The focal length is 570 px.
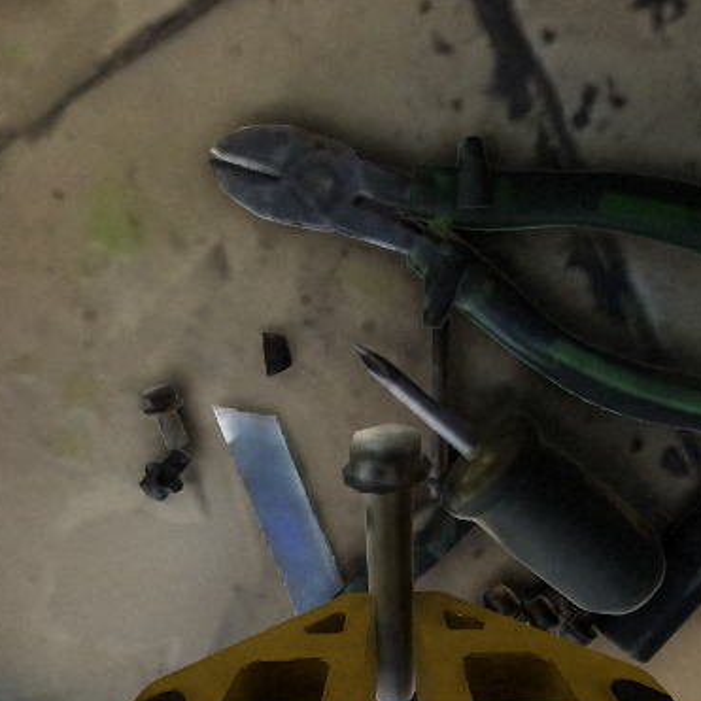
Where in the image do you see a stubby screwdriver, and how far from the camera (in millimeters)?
(609, 556), 132 millimeters

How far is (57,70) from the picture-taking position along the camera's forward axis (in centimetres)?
15.9

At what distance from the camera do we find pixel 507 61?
5.79 inches

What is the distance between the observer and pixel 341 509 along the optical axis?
0.167 metres

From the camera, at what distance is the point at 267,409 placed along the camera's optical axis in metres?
0.165

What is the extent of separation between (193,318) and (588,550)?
122 millimetres

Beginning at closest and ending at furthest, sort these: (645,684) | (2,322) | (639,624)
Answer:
(645,684), (639,624), (2,322)

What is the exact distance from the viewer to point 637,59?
14.4 centimetres

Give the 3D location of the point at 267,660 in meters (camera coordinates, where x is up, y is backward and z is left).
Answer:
(-0.039, -0.067, 0.010)

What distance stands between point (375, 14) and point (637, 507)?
14.9cm

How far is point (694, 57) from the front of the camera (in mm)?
142

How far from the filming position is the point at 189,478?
0.561 ft

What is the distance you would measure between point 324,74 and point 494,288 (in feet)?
0.224

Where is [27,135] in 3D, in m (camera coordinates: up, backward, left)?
(0.055, -0.162, 0.084)

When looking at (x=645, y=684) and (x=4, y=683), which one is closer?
(x=645, y=684)

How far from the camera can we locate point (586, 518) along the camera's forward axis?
5.19 inches

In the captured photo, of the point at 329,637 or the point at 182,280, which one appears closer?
the point at 329,637

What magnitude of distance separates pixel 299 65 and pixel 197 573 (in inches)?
5.80

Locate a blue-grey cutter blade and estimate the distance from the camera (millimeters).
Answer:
(259,435), 164 millimeters
